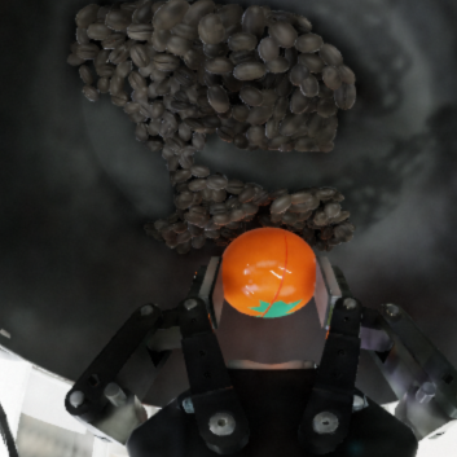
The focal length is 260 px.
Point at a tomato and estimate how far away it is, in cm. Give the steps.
Pixel: (268, 271)
Endpoints: (222, 272), (315, 272)
Size in the image = 315 - 222 = 93 px
Actual size ≈ 4.8 cm
Depth = focal length * actual size / size in the image = 260 * 4.8 / 93 = 13.4 cm
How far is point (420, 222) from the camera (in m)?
0.14
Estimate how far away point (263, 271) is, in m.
0.12
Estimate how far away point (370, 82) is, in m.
0.10
